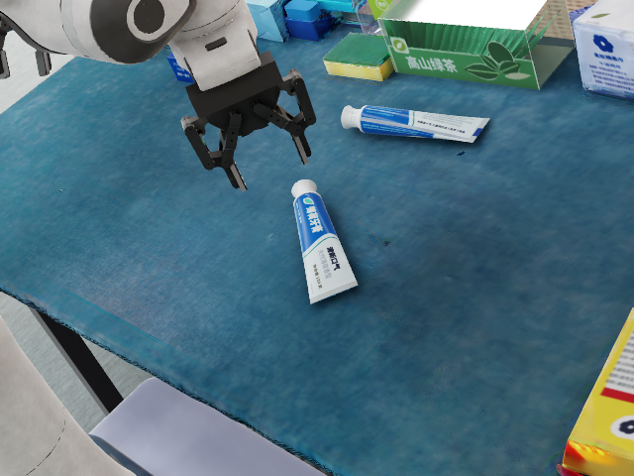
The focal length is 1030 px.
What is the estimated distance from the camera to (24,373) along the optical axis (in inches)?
34.80

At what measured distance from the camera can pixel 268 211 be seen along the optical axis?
1.348m

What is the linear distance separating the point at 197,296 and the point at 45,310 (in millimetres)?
235

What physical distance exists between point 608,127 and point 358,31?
20.82 inches

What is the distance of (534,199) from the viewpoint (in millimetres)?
1187

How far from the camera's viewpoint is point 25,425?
34.81 inches

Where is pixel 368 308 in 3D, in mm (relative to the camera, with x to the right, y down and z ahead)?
(57, 79, 1143)

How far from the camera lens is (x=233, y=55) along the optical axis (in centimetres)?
97.0

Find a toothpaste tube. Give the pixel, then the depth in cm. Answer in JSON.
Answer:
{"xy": [327, 270], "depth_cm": 119.4}

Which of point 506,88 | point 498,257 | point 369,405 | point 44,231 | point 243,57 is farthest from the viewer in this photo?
point 44,231

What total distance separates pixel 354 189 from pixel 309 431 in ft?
1.272

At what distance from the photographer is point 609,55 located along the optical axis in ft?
4.066

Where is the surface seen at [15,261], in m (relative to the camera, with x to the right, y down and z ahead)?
(-0.431, 0.033, 1.467)

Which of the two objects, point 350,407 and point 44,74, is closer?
point 350,407

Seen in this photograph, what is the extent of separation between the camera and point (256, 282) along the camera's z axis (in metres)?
1.246

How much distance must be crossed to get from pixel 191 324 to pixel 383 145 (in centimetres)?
36.1

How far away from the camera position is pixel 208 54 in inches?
38.51

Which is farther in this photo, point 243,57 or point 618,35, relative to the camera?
point 618,35
